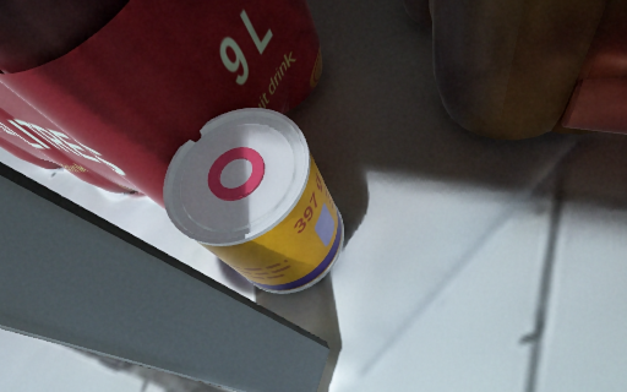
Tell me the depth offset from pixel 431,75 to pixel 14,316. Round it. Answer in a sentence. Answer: That's about -8 inches.
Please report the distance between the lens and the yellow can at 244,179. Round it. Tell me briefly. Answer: Approximately 8 inches.
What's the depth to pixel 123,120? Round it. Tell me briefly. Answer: 7 inches, roughly.
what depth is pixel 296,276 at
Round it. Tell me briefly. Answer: Roughly 9 inches from the viewpoint.
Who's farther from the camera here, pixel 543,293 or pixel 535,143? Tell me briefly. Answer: Looks like pixel 535,143.
